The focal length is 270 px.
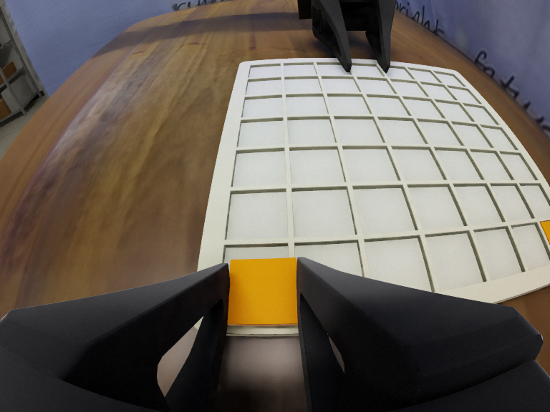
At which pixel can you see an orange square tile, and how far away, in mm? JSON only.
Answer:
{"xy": [256, 300], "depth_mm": 92}

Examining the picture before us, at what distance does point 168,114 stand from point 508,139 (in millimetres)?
269

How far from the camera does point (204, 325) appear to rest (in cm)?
7.7

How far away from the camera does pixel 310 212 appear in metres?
0.122

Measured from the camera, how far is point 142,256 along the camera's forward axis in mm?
116

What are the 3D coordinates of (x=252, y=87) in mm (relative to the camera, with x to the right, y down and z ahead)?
(-18, -93, 196)

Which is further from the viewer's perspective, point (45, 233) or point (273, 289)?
point (45, 233)

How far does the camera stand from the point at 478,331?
1.8 cm

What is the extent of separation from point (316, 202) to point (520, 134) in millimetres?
208

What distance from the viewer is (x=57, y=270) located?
0.112 m

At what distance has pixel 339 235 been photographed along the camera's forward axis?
11.1cm

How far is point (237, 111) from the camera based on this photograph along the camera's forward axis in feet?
0.559

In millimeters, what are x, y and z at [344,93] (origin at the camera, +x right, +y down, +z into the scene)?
(51, -82, 179)

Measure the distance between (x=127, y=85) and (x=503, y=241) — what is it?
34.3cm

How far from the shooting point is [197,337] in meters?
0.073

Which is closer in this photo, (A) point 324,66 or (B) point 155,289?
(B) point 155,289

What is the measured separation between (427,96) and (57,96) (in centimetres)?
44.3

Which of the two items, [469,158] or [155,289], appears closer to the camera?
[155,289]
